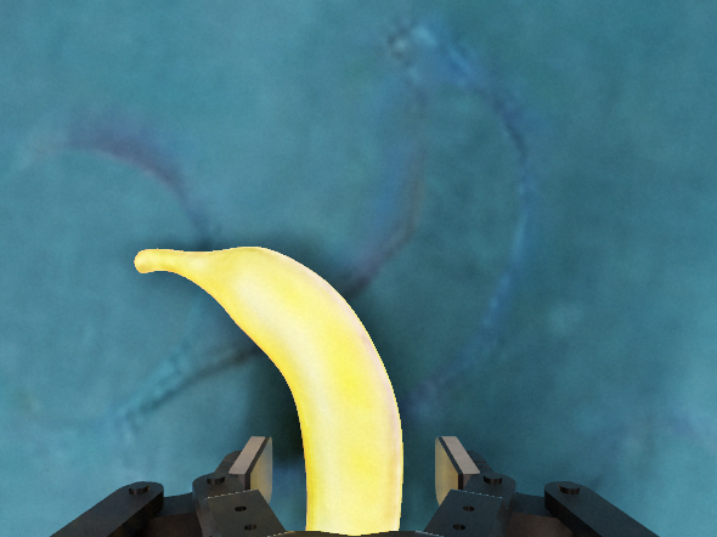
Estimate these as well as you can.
foreground pick, the yellow banana at (328, 399) vs the surface at (261, 225):
The yellow banana at (328, 399)
viewer distance to the surface at (77, 194):
199 mm
lens-to-surface at (0, 117) distance:
199 mm
the surface at (593, 417) depth from viewpoint:
201 mm
Distance (the surface at (181, 472), the yellow banana at (328, 399)):
76 mm
viewer distance to the surface at (181, 472):
198 mm
the surface at (0, 117) → the surface at (77, 194) length:
42 mm
point-to-point distance the surface at (630, 390)–the surface at (63, 360):
218 mm
